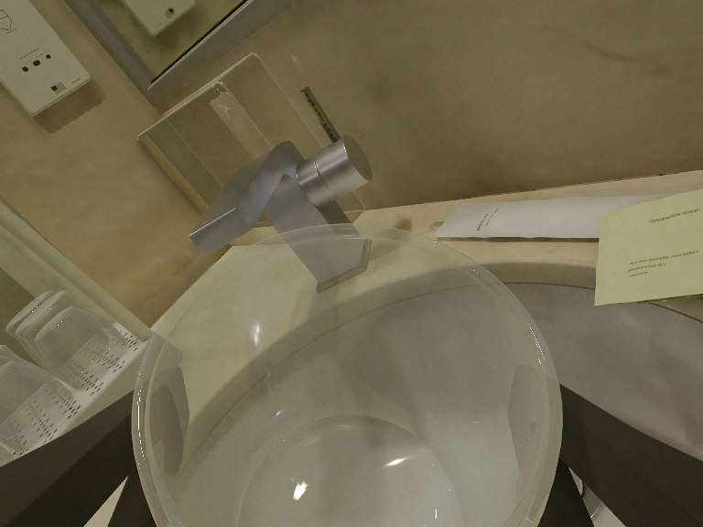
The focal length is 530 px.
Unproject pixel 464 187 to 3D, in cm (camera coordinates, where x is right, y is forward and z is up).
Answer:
(9.6, 45.2, 6.5)

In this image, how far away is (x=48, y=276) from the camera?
62.5cm

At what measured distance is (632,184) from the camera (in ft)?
1.127

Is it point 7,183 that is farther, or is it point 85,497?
point 7,183

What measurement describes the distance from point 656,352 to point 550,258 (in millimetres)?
82

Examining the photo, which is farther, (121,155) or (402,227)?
(121,155)

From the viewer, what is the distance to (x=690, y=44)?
0.891ft

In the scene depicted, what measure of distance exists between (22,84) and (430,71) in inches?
19.03

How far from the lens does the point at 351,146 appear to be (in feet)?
1.404

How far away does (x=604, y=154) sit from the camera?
347mm

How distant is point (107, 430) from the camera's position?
0.080m

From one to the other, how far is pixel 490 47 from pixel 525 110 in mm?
49

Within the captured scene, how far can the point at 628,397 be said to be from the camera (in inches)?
14.21

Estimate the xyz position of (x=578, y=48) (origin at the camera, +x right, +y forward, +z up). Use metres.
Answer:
(0.131, 0.308, 0.124)

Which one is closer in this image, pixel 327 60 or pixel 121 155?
pixel 327 60

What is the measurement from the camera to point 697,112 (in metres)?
0.293

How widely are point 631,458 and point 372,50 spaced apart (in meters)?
0.382
